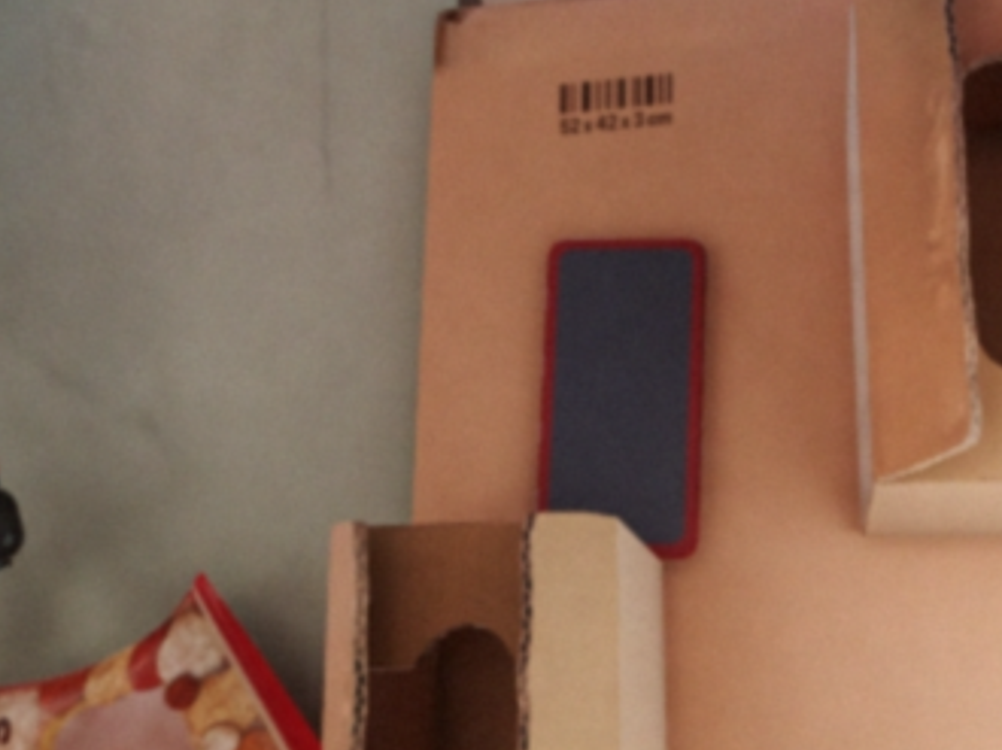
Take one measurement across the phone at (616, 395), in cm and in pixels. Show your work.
Real size ~ 8.1 cm
Endpoints: (540, 393), (703, 398)
Apparent size = sqrt((703 - 540)**2 + (398 - 393)**2) = 163 px
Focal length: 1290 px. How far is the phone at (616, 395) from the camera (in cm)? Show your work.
Distance from the camera = focal length * real size / apparent size = 1290 * 8.1 / 163 = 64.1 cm
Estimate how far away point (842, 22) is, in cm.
67.2
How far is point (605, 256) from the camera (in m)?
0.65
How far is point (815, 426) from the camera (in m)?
0.62
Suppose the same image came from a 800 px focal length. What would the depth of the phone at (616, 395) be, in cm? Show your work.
Distance from the camera = focal length * real size / apparent size = 800 * 8.1 / 163 = 39.8 cm
